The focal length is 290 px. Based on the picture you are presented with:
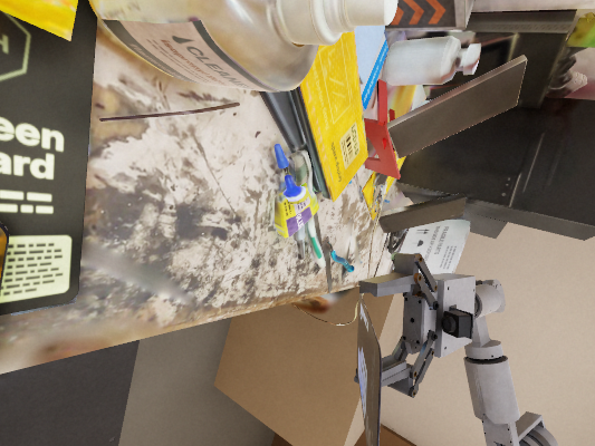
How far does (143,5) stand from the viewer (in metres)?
0.129

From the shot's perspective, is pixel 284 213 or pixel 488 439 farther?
pixel 488 439

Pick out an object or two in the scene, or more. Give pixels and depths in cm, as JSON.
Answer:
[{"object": "grey-brown rectangular slab", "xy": [476, 102], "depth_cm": 32.8}]

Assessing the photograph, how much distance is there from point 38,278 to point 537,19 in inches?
19.37

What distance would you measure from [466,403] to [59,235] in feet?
6.612

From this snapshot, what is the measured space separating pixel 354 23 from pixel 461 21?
0.960 feet

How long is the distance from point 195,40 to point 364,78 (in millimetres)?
244

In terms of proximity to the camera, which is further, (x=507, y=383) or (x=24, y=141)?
(x=507, y=383)

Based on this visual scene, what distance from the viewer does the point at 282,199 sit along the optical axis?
0.279m

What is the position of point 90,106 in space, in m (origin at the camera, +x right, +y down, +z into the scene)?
(-0.096, -0.055, 0.161)

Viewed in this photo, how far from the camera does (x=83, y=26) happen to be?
153 millimetres

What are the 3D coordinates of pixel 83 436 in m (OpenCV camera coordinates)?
(-0.365, 0.379, 0.541)

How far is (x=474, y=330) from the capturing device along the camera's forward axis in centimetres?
46.0

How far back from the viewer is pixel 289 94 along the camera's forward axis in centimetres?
25.7

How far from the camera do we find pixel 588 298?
4.094ft

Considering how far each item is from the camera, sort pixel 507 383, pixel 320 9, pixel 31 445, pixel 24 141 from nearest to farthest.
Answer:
pixel 320 9 < pixel 24 141 < pixel 507 383 < pixel 31 445

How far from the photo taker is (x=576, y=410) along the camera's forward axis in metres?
1.218

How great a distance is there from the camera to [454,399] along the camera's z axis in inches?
60.15
